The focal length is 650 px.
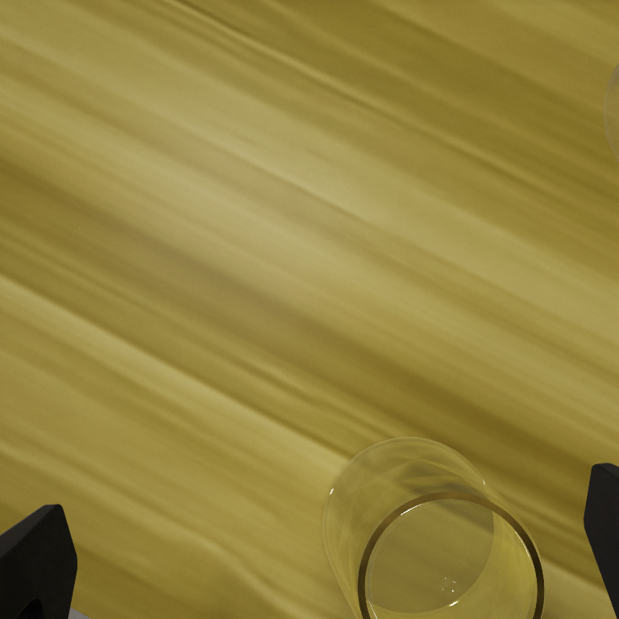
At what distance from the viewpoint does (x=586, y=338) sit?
27.2 centimetres

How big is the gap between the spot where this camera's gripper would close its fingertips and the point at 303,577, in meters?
0.167

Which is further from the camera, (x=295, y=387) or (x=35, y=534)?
(x=295, y=387)

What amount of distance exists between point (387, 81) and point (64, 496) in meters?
0.223

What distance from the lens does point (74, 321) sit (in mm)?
272

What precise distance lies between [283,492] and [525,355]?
0.116m

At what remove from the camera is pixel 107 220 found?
0.277 m

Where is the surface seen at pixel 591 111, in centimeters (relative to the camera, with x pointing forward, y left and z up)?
(28.2, -12.3, 8.6)

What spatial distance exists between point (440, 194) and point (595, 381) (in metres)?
0.102

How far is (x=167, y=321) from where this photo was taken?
0.894ft

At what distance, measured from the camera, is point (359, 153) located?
0.918 feet

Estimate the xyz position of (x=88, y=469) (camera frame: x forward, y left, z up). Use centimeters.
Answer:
(26.6, 9.1, -6.6)

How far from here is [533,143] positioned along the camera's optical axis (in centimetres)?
28.0

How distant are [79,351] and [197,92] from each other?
0.403ft

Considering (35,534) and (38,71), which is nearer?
(35,534)

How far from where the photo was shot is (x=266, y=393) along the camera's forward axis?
27.0 centimetres

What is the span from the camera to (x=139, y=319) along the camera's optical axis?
273 millimetres

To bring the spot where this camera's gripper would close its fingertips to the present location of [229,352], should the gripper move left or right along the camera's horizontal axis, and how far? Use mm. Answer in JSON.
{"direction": "left", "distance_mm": 37}

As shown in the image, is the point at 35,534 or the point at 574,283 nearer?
the point at 35,534

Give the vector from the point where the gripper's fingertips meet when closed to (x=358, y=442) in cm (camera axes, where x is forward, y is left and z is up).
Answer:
(15.6, -1.7, -2.0)

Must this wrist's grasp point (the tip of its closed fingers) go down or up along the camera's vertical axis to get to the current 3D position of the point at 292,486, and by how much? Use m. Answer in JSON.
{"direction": "down", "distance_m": 0.038}

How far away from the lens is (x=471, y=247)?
0.276m

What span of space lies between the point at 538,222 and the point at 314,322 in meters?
0.105

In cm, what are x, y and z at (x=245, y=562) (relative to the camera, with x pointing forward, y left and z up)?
(26.3, 2.6, -10.3)

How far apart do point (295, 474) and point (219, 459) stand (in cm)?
3.2
